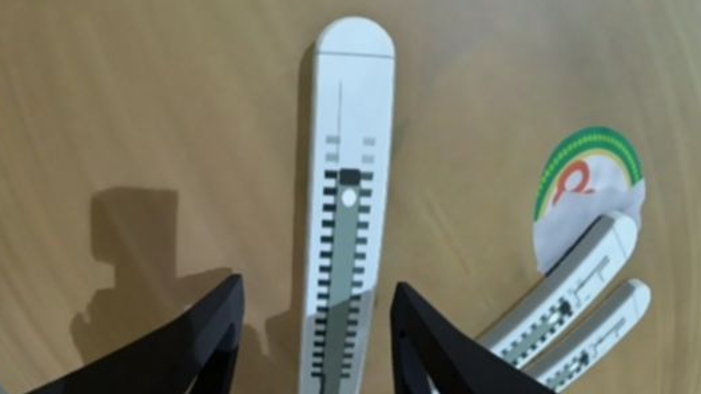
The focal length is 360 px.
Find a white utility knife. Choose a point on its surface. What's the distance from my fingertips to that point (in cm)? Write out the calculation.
Where the fingertips would meet: at (318, 294), depth ≈ 10.4 cm
White utility knife: at (346, 155), depth ≈ 9.8 cm
Forward = object depth - fingertip depth = 9.8 - 10.4 = -0.6 cm
Right of the fingertips ≈ 0.7 cm
Down from the fingertips ≈ -4.2 cm
Straight-line distance = sqrt(forward^2 + right^2 + down^2) = sqrt((-0.6)^2 + 0.7^2 + (-4.2)^2) = 4.3 cm
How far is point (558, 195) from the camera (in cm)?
10.6
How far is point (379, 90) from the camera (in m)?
0.09
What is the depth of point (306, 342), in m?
0.11
